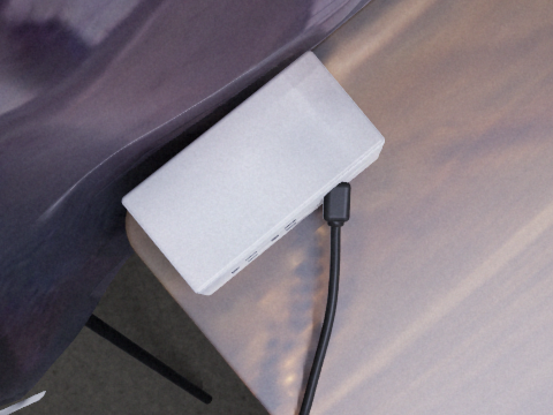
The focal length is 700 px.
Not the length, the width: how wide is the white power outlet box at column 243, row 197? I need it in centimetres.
7.5

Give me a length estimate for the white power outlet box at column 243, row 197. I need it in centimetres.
13.9

